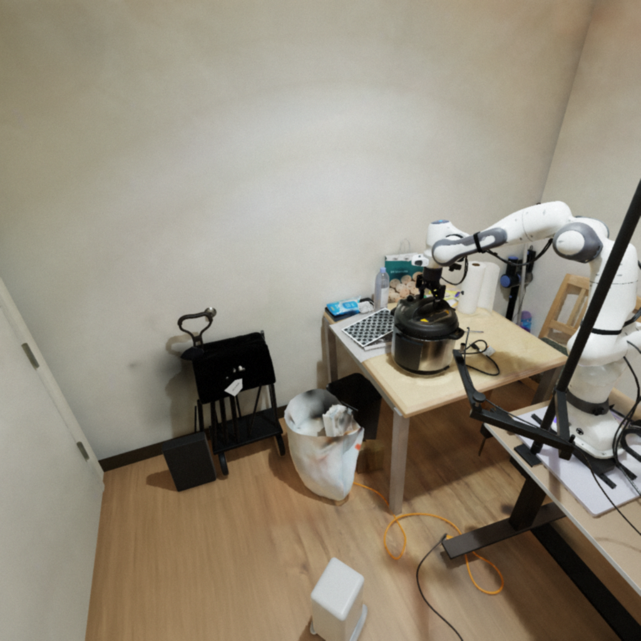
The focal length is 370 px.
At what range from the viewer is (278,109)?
160.6 cm

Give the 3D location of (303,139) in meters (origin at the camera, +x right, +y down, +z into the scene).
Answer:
(-0.079, -0.828, 1.704)

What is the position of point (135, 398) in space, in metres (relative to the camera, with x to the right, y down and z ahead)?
(-1.012, 0.426, 2.034)

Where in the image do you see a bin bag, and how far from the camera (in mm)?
[323,464], 1835 mm

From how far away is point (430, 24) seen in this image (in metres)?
1.665

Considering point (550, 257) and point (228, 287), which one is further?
point (550, 257)

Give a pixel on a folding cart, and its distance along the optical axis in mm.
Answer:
[213,366], 1845 mm

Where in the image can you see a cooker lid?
(438,322)

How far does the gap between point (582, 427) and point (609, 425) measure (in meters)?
0.072

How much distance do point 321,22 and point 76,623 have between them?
8.515 feet

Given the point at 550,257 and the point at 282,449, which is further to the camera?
the point at 550,257

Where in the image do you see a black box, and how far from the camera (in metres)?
[199,465], 2.015 metres

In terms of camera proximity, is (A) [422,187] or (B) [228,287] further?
(A) [422,187]

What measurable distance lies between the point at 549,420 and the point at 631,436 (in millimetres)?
391

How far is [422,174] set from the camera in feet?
6.615

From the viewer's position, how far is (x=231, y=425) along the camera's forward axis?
2236 mm

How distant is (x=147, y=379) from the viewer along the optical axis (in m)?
2.003

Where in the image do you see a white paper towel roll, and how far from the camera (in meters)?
(474, 289), 2.017 meters

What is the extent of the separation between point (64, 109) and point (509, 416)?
6.430 feet

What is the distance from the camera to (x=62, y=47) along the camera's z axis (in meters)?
1.273

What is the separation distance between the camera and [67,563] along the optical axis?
1512 millimetres

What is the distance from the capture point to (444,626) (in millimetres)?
1513
